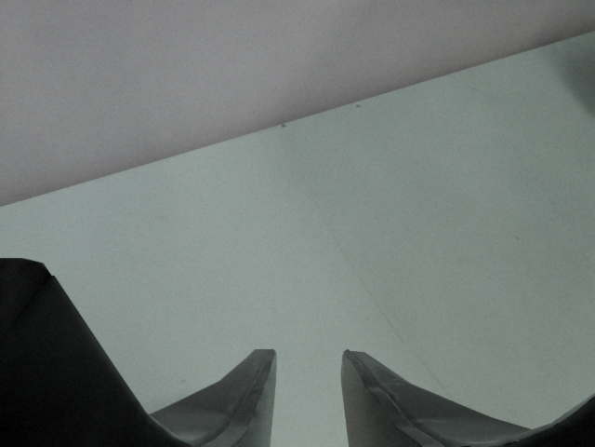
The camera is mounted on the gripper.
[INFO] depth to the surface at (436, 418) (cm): 7
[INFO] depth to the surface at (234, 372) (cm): 10
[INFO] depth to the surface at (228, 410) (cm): 7
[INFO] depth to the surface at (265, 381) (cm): 9
